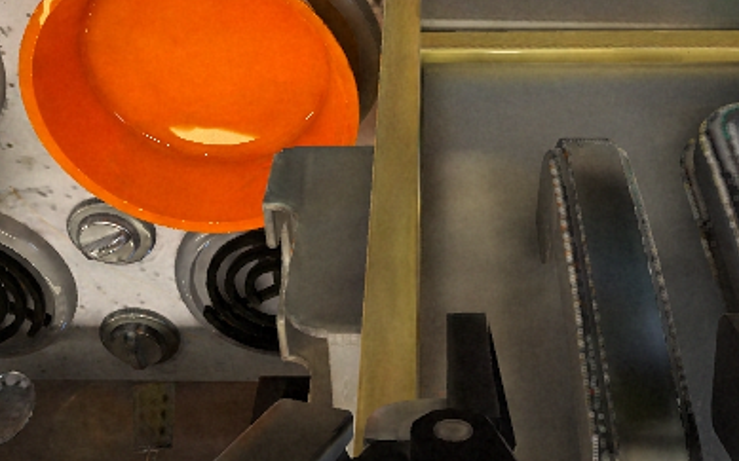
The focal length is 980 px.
Out of the orange bowl at pixel column 139, row 57 and the hob knob at pixel column 124, row 344, the one further from the camera is the hob knob.
Straight-line distance, the hob knob at pixel column 124, row 344 to point column 384, row 355: 48cm.
Looking at the hanging utensil at pixel column 6, row 406 and point column 477, row 279, the one further back is the hanging utensil at pixel column 6, row 406.
The estimated depth of the hanging spatula at pixel column 156, row 422 from the camera is 59cm.
